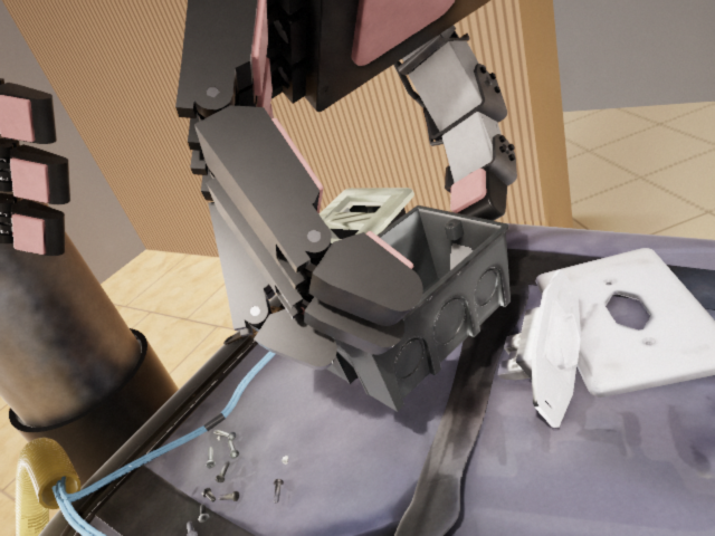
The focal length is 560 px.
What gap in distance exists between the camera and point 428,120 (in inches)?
13.35

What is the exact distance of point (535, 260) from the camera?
42.2cm

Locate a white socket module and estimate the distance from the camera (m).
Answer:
(555,346), 0.305 m

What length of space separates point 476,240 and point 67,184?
0.243 m

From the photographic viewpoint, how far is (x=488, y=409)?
321 mm

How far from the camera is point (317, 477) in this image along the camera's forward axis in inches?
12.45

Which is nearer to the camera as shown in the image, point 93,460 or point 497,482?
point 497,482

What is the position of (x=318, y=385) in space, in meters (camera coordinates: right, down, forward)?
(-0.026, 0.080, 0.378)

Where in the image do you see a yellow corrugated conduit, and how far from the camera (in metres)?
(45, 456), 0.363 metres

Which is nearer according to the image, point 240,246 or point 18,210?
point 240,246

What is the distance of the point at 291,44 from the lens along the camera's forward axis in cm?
23.7

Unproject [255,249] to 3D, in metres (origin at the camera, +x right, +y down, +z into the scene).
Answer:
(-0.037, -0.007, 0.200)

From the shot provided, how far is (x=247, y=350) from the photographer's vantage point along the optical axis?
0.432 m

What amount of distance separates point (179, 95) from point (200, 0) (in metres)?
0.036

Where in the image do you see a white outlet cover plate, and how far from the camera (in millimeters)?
[659, 346], 317 millimeters

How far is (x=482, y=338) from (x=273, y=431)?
14.8cm

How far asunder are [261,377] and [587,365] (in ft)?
0.714

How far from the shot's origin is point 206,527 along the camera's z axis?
309 mm

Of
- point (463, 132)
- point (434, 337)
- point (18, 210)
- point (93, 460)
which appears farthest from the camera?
point (93, 460)

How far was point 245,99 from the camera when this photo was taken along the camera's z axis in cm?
20.0
